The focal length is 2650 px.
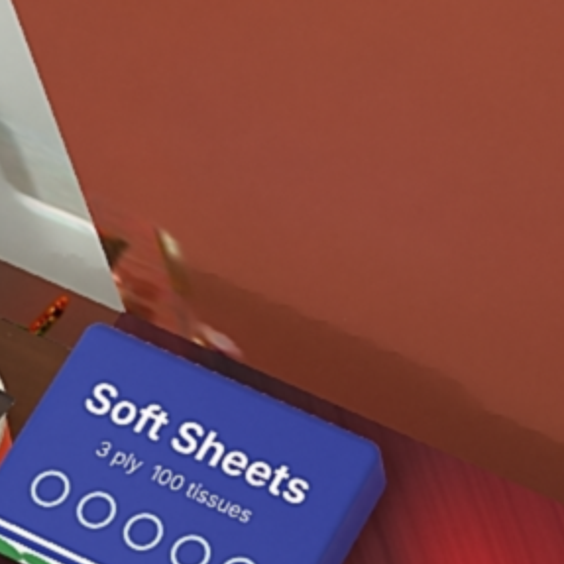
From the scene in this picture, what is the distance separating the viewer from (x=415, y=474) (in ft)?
4.088

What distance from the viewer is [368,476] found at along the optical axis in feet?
3.970

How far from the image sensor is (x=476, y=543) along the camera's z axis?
1225 millimetres

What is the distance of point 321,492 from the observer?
1.205 metres

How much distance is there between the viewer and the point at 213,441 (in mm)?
1224

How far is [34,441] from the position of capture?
123.6 cm

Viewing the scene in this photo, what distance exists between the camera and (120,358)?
125.2 cm

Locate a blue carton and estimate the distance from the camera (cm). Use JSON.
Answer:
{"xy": [197, 559], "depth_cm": 119.6}
